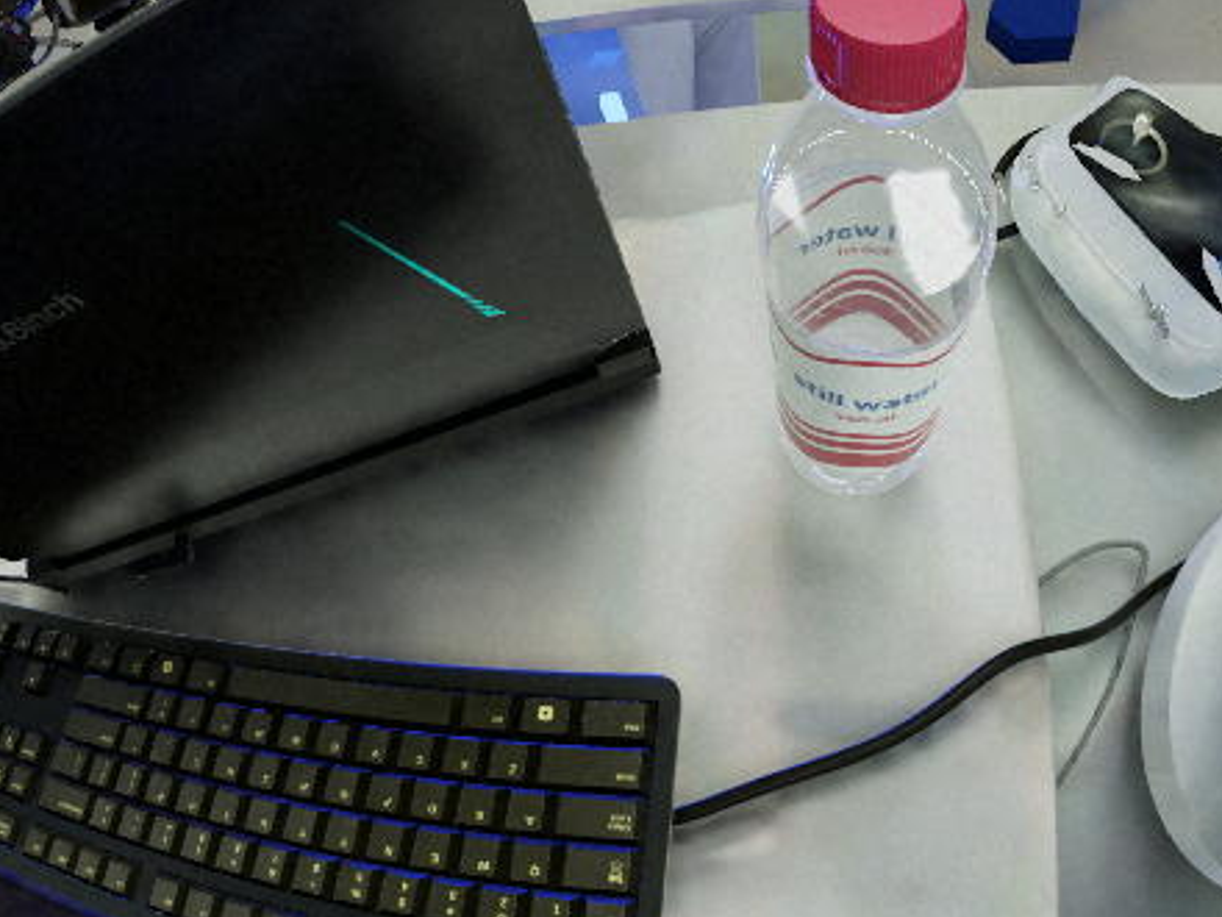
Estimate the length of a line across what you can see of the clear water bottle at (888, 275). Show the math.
True size ~ 5.9 cm
Endpoints: (760, 275), (988, 275)
Size in the image = 988 - 760 = 228 px
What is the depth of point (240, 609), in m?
0.37
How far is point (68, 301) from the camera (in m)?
0.22
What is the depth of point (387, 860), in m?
0.26
